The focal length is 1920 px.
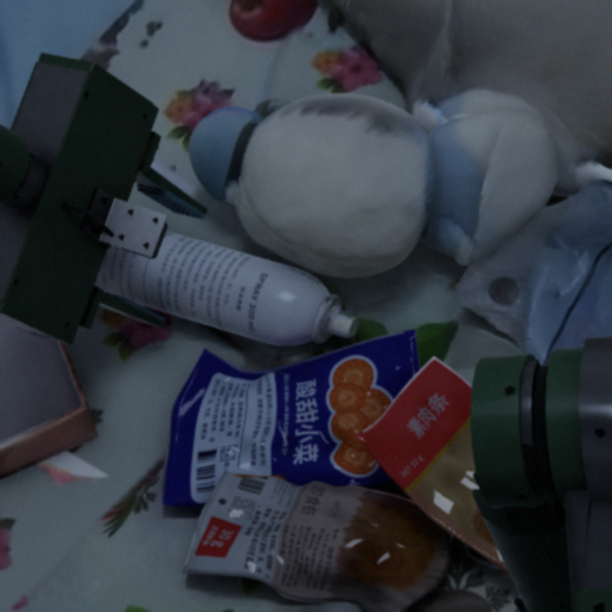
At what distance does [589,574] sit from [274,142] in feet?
2.04

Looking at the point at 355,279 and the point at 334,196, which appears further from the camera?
the point at 355,279

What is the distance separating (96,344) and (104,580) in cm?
17.0

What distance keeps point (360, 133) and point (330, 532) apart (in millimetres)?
246

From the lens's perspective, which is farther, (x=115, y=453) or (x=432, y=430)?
(x=115, y=453)

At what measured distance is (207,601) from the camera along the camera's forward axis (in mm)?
1156

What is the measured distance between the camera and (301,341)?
1.21 m

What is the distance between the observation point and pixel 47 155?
1.10m

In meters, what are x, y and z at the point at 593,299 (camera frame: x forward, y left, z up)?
(1.191, -0.178, 0.004)

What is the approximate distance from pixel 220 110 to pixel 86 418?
8.54 inches

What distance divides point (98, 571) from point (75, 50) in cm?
41.1

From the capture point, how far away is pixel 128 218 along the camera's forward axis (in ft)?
3.74

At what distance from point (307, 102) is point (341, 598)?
0.32 metres

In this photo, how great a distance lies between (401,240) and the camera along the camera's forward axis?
1.18m

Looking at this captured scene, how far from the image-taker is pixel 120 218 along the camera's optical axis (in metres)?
1.14

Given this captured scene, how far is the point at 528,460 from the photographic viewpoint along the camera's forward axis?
628mm

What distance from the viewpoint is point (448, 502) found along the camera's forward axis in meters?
1.12

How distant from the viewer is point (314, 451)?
117.8cm

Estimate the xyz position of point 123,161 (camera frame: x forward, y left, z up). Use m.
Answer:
(1.148, 0.109, 0.086)

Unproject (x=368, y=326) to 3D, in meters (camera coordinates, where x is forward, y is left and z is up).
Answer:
(1.235, -0.040, -0.013)

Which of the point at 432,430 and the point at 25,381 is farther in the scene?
the point at 25,381
